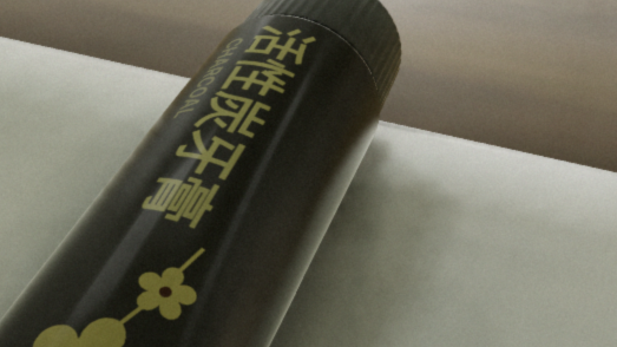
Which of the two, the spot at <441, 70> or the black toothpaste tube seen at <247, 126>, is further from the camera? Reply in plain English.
Farther: the spot at <441, 70>
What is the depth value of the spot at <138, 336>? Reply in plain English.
Close to 178 millimeters.
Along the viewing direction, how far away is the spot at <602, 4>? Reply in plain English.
The depth is 340 millimeters.
